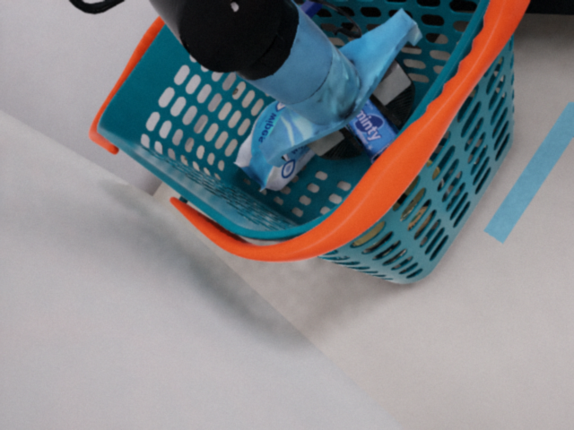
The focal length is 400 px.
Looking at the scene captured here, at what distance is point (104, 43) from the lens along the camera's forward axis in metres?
0.537

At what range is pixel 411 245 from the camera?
286mm

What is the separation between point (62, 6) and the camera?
492mm

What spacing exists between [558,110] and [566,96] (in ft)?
0.052

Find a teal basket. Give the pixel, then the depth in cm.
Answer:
(369, 209), 19.3 cm

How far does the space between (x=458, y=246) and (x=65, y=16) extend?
53.5 centimetres

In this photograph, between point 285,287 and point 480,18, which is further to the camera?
point 285,287

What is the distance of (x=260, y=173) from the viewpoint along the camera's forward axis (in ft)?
1.630

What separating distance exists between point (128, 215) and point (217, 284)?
0.389 feet

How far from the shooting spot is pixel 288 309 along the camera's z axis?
1.389 ft

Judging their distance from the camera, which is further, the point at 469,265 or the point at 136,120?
the point at 136,120

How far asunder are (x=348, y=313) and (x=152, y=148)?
0.282 metres

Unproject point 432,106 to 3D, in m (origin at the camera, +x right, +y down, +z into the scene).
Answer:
(0.070, -0.052, 0.190)

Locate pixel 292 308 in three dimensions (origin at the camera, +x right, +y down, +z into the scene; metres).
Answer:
(0.006, 0.100, 0.421)

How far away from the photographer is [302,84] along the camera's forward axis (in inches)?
10.51

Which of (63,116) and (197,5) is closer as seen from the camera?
(197,5)

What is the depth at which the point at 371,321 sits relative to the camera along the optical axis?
36.7cm

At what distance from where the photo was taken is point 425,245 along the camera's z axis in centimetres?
30.5
